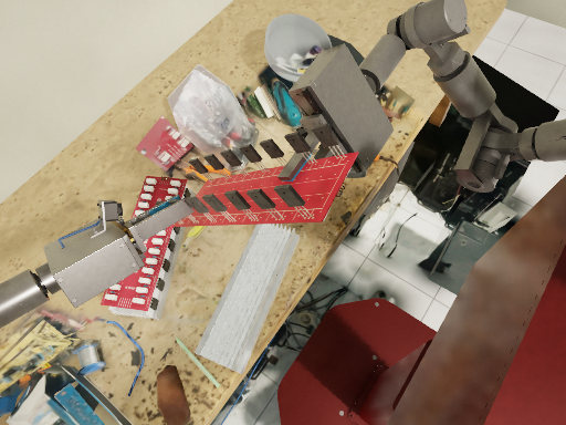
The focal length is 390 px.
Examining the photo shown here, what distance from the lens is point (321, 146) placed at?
0.53 m

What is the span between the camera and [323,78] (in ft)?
1.55

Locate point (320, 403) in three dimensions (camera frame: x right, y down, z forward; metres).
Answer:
(0.103, 0.529, 1.092)

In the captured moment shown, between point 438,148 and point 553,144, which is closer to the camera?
point 553,144

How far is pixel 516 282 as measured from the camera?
11.13 inches

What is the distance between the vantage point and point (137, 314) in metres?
0.80

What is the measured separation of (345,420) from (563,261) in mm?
996

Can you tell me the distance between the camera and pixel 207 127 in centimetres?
97.1

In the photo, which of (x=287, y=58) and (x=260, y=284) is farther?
(x=287, y=58)

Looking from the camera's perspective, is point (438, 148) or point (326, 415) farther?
point (438, 148)

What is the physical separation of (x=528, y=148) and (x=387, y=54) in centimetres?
26.3

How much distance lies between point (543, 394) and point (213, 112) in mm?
913

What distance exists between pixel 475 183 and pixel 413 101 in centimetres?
43.3

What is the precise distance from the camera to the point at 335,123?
492mm

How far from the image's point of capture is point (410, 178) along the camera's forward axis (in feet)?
5.60

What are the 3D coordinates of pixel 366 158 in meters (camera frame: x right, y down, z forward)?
(0.113, -0.072, 0.532)

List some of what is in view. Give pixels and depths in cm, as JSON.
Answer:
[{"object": "orange pliers", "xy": [184, 166], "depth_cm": 97.8}, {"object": "red circuit board", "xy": [287, 201], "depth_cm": 38.9}, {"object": "silver finned heat sink", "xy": [228, 329], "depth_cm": 75.0}, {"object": "yellow circuit board", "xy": [38, 341], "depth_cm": 80.0}, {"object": "black equipment", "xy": [475, 203], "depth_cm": 155.2}]

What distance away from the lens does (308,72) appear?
1.634 ft
